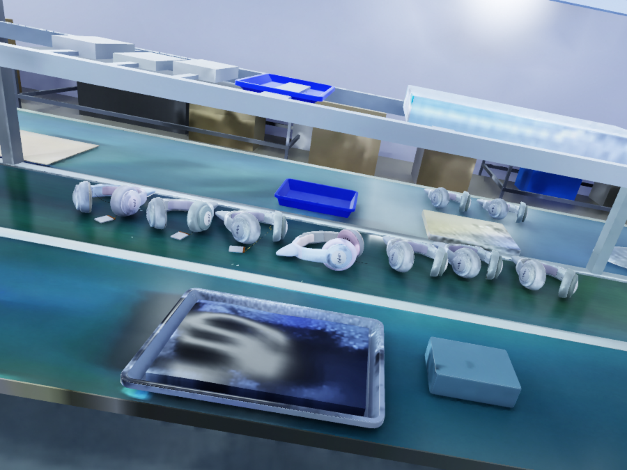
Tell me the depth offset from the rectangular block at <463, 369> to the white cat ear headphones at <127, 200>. 0.48 m
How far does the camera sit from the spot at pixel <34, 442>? 1.45 m
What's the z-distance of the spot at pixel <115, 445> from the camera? 1.46 m
